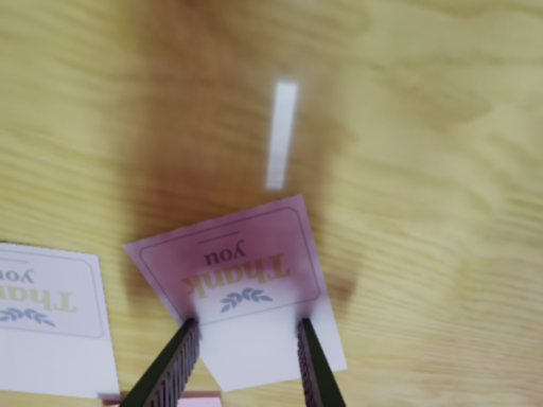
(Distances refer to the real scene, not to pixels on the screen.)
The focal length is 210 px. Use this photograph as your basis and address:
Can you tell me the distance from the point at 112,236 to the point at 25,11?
0.302 ft

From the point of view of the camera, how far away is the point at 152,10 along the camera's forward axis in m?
0.07

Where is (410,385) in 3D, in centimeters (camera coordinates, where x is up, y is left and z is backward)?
(-13.9, -10.7, -15.9)

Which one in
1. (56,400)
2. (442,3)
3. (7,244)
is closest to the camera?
(442,3)

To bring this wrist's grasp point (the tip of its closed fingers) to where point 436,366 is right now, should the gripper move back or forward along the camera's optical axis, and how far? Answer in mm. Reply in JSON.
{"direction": "forward", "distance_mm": 19}

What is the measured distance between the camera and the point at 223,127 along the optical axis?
0.09 metres

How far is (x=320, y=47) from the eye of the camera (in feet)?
0.25

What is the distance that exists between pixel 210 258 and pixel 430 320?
0.469 feet

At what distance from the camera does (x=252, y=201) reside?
0.331 ft

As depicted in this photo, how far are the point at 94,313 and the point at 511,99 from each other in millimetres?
237

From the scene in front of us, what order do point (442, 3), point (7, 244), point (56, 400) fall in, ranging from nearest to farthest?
point (442, 3) < point (7, 244) < point (56, 400)

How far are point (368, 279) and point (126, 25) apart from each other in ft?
0.52

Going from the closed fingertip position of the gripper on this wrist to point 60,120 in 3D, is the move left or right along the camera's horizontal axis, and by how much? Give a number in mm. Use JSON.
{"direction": "left", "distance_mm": 73}

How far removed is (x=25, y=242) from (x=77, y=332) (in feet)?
0.22

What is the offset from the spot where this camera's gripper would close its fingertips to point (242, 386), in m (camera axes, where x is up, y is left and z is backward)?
(-0.055, 0.008, -0.025)

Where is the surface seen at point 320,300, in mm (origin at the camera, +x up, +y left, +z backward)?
(-58, -29, -124)

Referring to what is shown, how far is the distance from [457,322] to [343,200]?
0.12 meters

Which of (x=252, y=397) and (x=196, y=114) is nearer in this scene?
(x=196, y=114)

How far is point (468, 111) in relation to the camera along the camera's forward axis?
0.283 ft

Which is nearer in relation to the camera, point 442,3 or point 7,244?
point 442,3

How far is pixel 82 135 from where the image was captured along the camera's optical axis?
0.292ft

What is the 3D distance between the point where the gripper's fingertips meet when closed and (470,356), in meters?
0.16

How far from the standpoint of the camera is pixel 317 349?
10.3 centimetres

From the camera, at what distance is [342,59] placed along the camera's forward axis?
79 mm

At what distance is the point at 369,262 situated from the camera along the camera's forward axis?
0.12 metres

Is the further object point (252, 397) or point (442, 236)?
point (252, 397)

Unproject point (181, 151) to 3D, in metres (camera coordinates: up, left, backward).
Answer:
(0.023, 0.040, -0.092)
